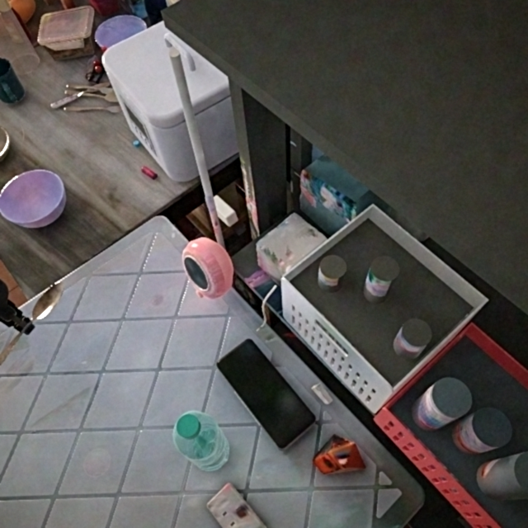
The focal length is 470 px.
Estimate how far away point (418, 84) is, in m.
0.405
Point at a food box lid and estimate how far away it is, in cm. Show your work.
Pixel: (73, 30)
Opposite edges: (39, 31), (92, 25)
Apparent span = sqrt((92 - 39)^2 + (31 - 25)^2) = 53 px
Physical span: about 15.0 cm
Depth = focal length * physical span / apparent span = 470 * 15.0 / 53 = 133.0 cm
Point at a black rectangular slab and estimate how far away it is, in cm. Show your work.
Pixel: (254, 366)
Opposite edges: (232, 349), (300, 437)
Apparent span = sqrt((300 - 232)^2 + (437 - 349)^2) = 111 px
Physical span: about 19.9 cm
Depth = focal length * physical span / apparent span = 470 * 19.9 / 111 = 84.3 cm
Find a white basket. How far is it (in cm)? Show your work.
Pixel: (372, 298)
Opposite edges: (322, 244), (432, 358)
Apparent span = sqrt((432 - 322)^2 + (358 - 244)^2) = 158 px
Physical span: about 25.8 cm
Depth = focal length * physical span / apparent span = 470 * 25.8 / 158 = 76.7 cm
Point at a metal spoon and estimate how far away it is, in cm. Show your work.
Pixel: (50, 299)
Opposite edges: (32, 316), (64, 285)
Apparent span = sqrt((64 - 32)^2 + (316 - 285)^2) = 45 px
Physical span: about 8.2 cm
Depth = focal length * physical span / apparent span = 470 * 8.2 / 45 = 85.6 cm
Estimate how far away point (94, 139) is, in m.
1.236
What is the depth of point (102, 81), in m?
1.338
